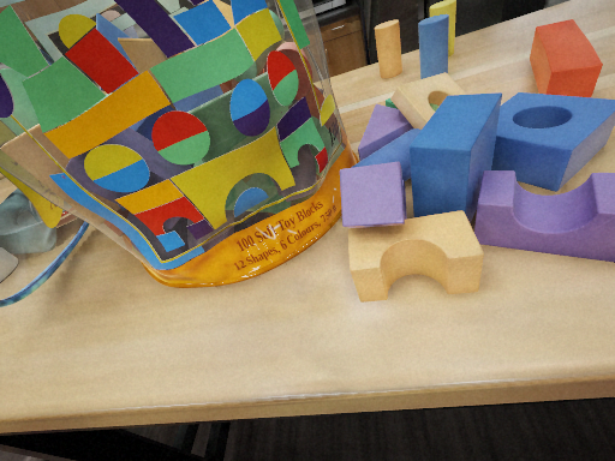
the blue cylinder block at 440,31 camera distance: 38.4 cm.
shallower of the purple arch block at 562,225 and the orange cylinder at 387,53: The purple arch block.
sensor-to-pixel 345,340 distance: 18.4 cm.
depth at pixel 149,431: 120.6 cm.
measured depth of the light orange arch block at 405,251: 18.8 cm.
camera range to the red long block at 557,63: 28.2 cm.
